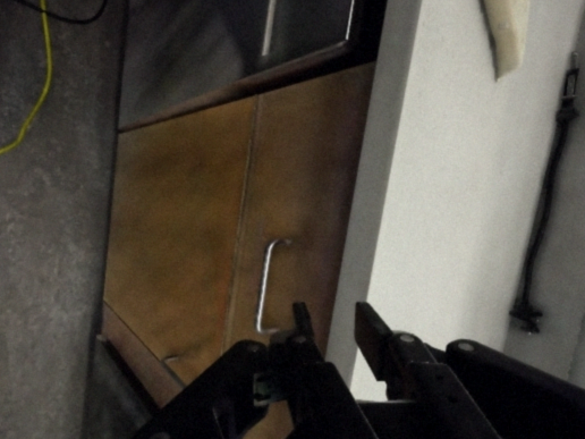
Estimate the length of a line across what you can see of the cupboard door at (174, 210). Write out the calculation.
Physical size: about 45.1 cm
Endpoints: (155, 355), (188, 114)
Apparent size = sqrt((188 - 155)^2 + (355 - 114)^2) = 243 px
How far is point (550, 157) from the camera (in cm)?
63.5
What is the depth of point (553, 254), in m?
0.63
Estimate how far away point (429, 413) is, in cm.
8.1
